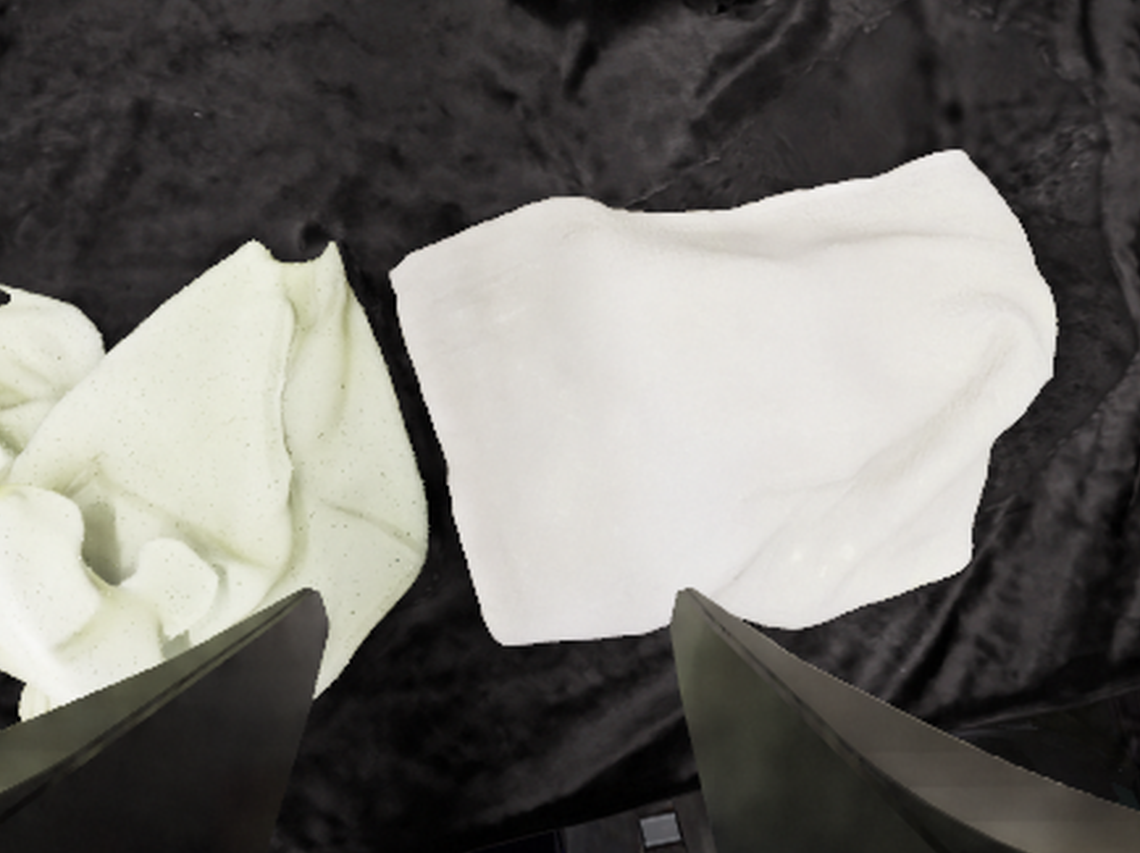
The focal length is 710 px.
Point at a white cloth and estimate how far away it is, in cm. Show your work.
Location: (597, 423)
Edges: (441, 440), (1052, 368)
Apparent size = sqrt((1052 - 441)**2 + (440 - 368)**2) = 615 px
Real size ~ 25.0 cm
Distance from the camera = focal length * real size / apparent size = 710 * 25.0 / 615 = 28.9 cm
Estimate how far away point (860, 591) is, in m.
0.30
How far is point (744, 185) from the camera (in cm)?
31.5
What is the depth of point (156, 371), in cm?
29.5
